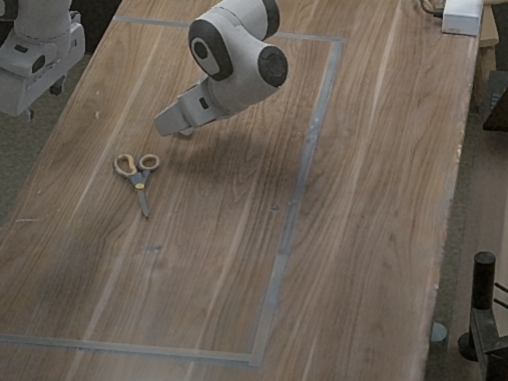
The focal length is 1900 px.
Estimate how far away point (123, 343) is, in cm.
290.5
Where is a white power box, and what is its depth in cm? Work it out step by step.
Pixel: (456, 16)
Edges: (444, 7), (481, 11)
Size in pixels = √((481 - 444)² + (11 - 7)²) = 37 px
Physical size ≈ 7.4 cm
Depth = focal length × physical size / size in pixels = 1900 × 7.4 / 37 = 380.0 cm
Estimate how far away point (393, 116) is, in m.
3.507
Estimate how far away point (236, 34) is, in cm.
319.8
